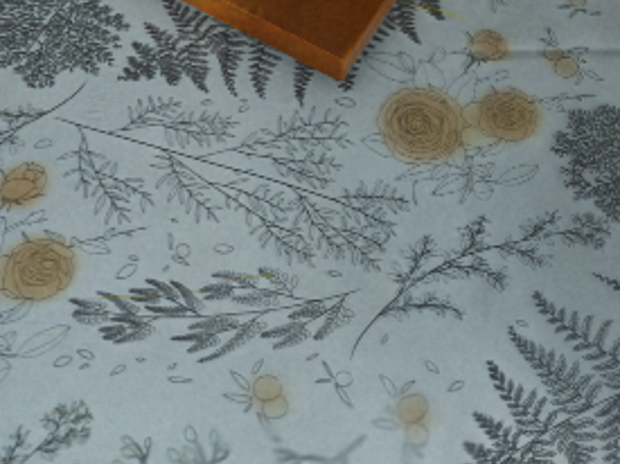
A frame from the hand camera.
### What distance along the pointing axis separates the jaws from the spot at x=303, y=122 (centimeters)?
23.1 centimeters.

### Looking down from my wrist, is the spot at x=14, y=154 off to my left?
Yes.

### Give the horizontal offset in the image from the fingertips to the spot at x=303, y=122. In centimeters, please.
2.7 centimeters left.

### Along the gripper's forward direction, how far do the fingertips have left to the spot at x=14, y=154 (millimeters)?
204 millimeters.

